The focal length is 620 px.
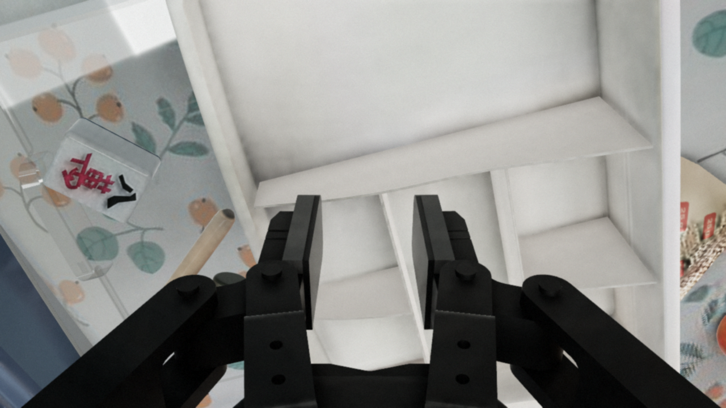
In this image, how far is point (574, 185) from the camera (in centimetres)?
27.3

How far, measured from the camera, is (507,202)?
0.777 feet

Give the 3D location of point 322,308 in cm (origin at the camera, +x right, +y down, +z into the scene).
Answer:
(-1.8, 4.6, 27.5)

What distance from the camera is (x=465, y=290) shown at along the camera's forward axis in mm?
140

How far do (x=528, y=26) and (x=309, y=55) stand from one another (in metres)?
0.09

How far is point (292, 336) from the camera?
0.392 feet

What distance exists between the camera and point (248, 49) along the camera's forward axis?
9.34 inches

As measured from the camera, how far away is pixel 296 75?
0.798ft

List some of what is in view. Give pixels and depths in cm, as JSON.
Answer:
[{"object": "white compartmented container", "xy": [596, 258], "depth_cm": 25.9}, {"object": "mahjong tile", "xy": [79, 163], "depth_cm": 29.5}, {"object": "beige rod", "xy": [205, 244], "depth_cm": 33.3}]

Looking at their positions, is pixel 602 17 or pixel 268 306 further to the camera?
pixel 602 17

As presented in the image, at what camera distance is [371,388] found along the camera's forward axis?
0.12 m

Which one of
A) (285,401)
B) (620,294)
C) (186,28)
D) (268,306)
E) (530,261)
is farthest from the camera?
(620,294)

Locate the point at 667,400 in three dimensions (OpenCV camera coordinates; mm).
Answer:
(55, 35, 112)

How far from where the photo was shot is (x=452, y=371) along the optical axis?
0.11 meters

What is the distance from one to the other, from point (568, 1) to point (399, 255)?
0.386 ft

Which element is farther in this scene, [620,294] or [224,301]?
[620,294]

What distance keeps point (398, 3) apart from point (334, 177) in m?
0.07
